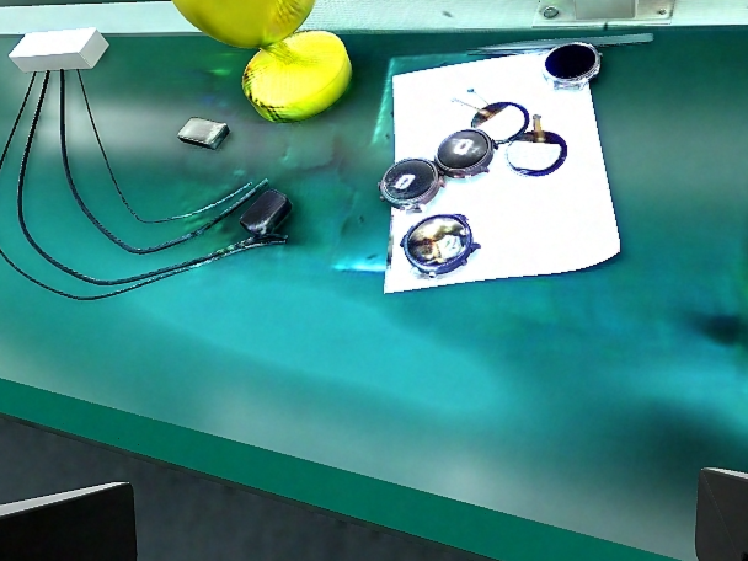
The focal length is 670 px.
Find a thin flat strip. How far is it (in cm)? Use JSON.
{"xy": [532, 47], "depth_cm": 53.2}
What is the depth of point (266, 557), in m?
1.139
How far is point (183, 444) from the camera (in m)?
0.410
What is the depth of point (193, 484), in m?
1.255
